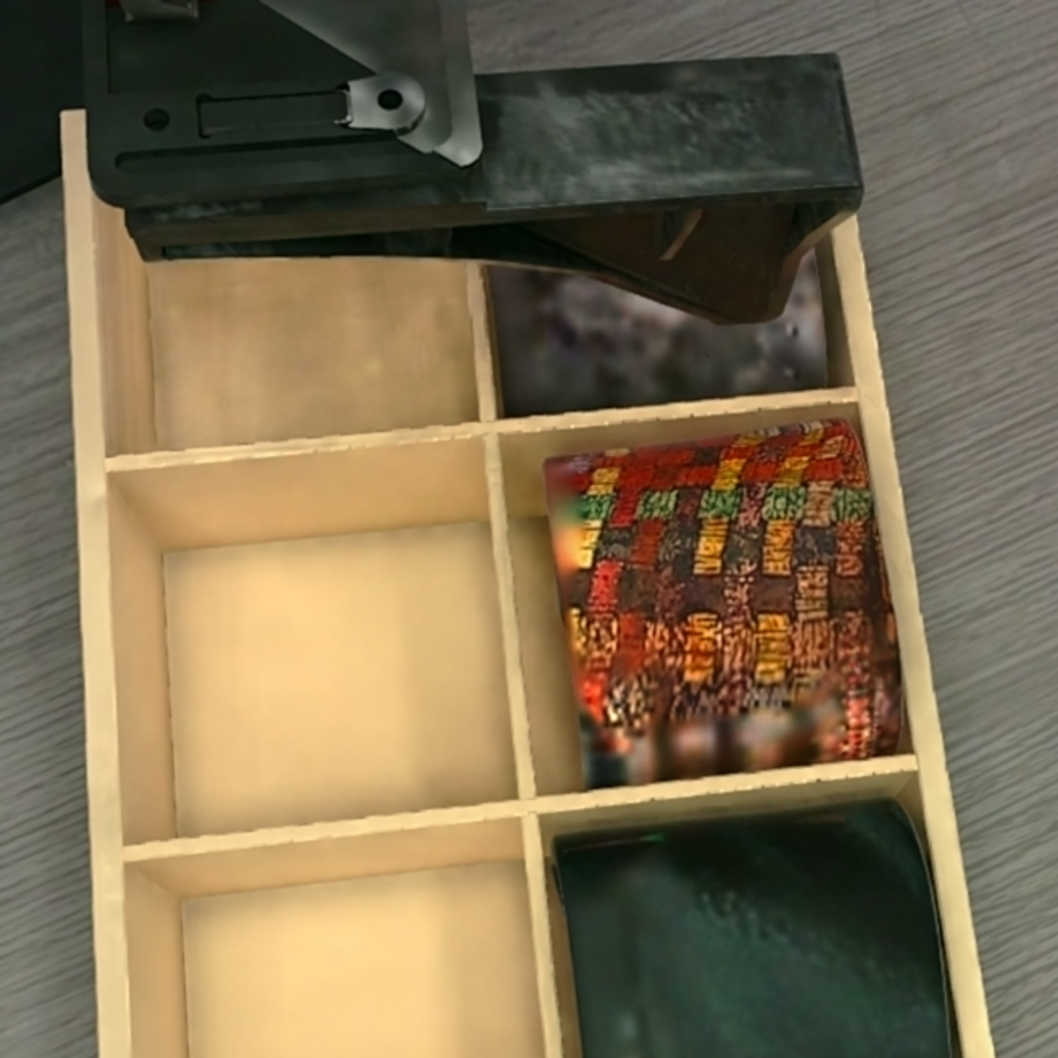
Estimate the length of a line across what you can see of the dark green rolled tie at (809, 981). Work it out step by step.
Physical span ≈ 6.8 cm
Opposite edges: (577, 1017), (941, 961)
Span in the image = √((941 - 577)² + (1017 - 961)²) = 368 px
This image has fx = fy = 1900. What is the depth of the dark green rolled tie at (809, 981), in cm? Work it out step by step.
Depth = focal length × physical span / span in the image = 1900 × 6.8 / 368 = 35.1 cm
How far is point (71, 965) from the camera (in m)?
0.398
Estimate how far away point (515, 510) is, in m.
0.422
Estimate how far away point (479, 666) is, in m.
0.417
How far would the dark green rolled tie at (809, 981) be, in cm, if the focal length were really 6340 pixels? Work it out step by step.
Depth = focal length × physical span / span in the image = 6340 × 6.8 / 368 = 117.2 cm
